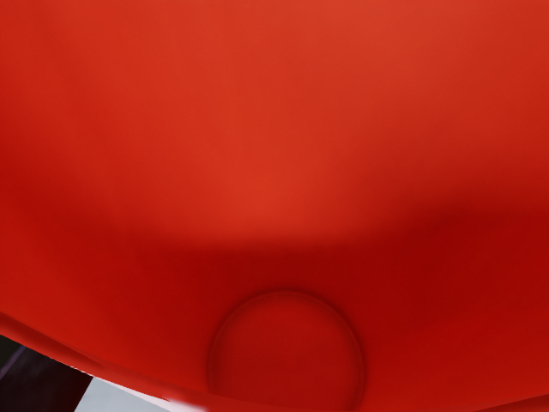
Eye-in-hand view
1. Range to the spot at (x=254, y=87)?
Approx. 86 mm
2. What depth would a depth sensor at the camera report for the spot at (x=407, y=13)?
Approx. 69 mm
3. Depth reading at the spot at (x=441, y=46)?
Approx. 68 mm
